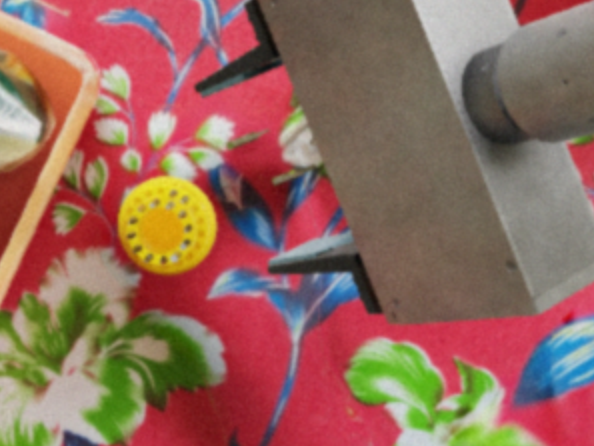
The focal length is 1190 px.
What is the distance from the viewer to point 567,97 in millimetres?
395

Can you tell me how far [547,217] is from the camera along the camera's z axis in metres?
0.448

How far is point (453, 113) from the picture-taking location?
43.3 centimetres

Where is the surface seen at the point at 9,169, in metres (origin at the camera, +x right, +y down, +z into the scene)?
(-0.159, -0.030, 0.648)

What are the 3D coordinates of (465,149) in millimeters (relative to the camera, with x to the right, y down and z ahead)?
(58, -26, 435)

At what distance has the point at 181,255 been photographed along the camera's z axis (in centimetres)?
65.5

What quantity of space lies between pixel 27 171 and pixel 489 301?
0.314 metres

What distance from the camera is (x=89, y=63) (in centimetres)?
59.8

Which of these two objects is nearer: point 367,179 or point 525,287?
point 525,287

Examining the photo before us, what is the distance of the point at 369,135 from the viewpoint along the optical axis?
47.1 centimetres

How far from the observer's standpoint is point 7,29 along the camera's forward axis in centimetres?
59.8

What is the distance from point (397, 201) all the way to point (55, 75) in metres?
0.267

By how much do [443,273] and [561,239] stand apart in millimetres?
45

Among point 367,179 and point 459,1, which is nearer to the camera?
point 459,1

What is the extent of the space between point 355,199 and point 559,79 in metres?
0.120

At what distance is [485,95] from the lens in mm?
424

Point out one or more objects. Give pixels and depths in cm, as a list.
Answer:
- yellow bit holder [157, 227]: 66.7 cm
